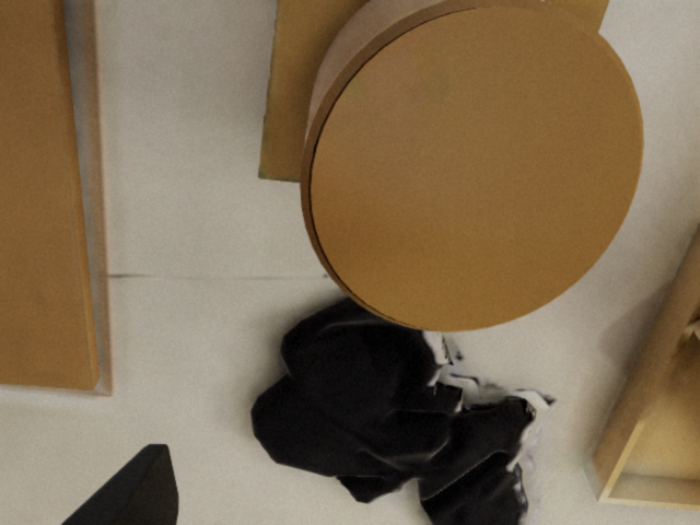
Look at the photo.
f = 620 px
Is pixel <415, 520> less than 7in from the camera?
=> No.
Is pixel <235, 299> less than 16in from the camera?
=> Yes.
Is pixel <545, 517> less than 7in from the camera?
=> No.
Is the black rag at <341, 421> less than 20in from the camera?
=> Yes.
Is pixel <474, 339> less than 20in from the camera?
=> Yes.
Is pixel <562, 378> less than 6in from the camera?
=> No.
